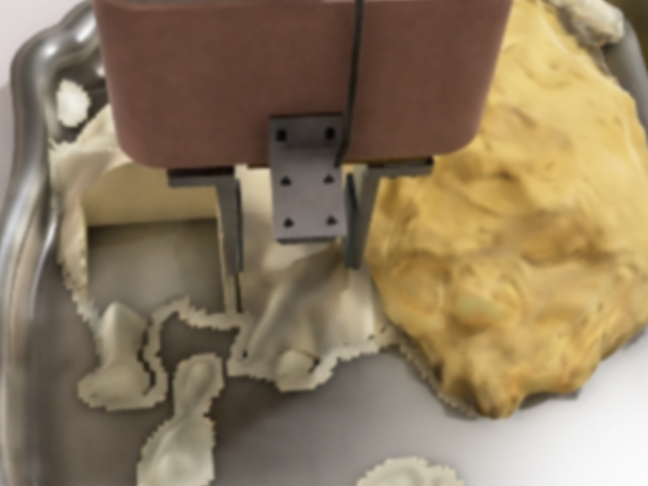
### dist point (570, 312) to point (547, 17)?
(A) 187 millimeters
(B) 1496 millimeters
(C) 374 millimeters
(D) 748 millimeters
(A) 187 millimeters

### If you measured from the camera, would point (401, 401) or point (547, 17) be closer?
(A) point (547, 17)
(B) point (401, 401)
(B) point (401, 401)

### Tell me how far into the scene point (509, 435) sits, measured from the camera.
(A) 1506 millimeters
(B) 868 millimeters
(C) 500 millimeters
(C) 500 millimeters

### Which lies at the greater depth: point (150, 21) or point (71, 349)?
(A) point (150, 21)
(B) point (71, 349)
(B) point (71, 349)

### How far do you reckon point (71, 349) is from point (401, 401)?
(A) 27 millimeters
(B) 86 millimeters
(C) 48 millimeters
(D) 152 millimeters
(D) 152 millimeters

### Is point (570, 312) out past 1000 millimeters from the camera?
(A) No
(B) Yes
(A) No

